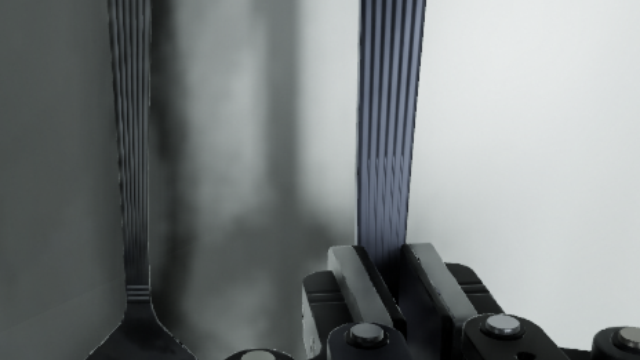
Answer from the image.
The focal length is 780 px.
**Question:** Tell me how far into the scene the surface at (46, 275) sits, measured from the camera. Tell me briefly.
**Answer:** The surface at (46, 275) has a depth from the camera of 204 mm.

**Question:** How far does the camera sit from the surface at (112, 130)? Tell me briefly.
**Answer:** From the lens, the surface at (112, 130) is about 196 mm away.

**Question:** is the surface at (618, 308) further away than 370 mm from cam
(Y/N)
**Answer:** N.

**Question:** Depth reading at the surface at (280, 346)? Tell me briefly.
**Answer:** The surface at (280, 346) is at a depth of 220 mm.

**Question:** What distance is the surface at (214, 250) from the camera at? Tell me briefly.
**Answer:** The estimated depth of the surface at (214, 250) from the camera is 209 mm.

